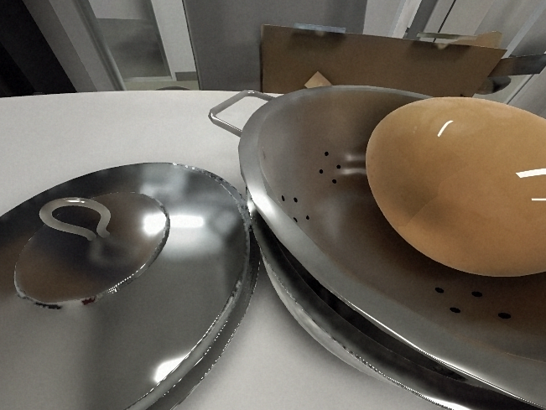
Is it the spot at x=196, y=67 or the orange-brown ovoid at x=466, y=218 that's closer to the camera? The orange-brown ovoid at x=466, y=218
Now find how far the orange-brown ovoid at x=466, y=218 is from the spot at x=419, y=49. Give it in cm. 49.1 cm
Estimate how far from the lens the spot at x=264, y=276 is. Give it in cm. 6.9 cm
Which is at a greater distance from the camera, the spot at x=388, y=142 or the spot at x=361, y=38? The spot at x=361, y=38
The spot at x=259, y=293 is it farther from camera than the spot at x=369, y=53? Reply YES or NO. NO
